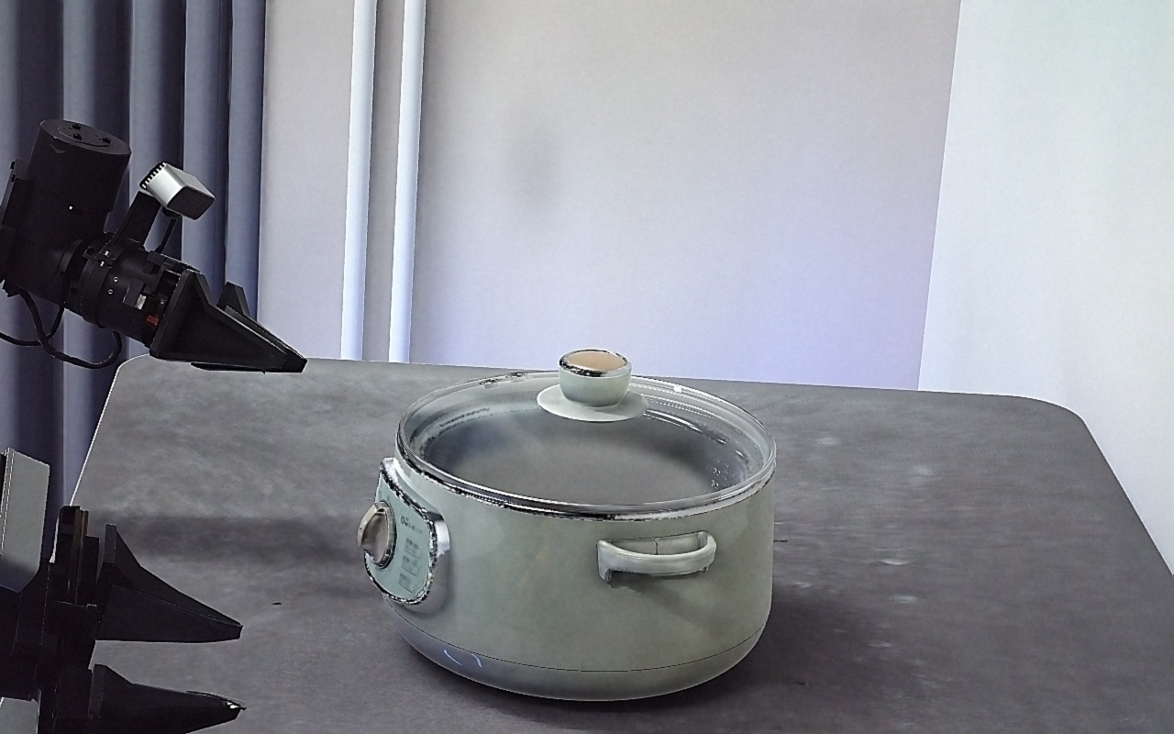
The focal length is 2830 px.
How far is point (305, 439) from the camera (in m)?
2.125
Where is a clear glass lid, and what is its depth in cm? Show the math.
Position in the image: (544, 417)
Opposite edges: (398, 431), (769, 431)
Span in pixels = 769 - 398 = 371 px
True span ≈ 23.5 cm
Distance = focal length * true span / span in pixels = 2830 * 23.5 / 371 = 179.3 cm
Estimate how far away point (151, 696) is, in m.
1.339
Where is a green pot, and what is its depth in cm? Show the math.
Position in the image: (592, 594)
Opposite edges: (364, 554), (772, 589)
Span in pixels = sqrt((772 - 364)^2 + (589 - 554)^2) = 409 px
True span ≈ 25.3 cm
Distance = focal length * true span / span in pixels = 2830 * 25.3 / 409 = 175.1 cm
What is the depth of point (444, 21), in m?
2.887
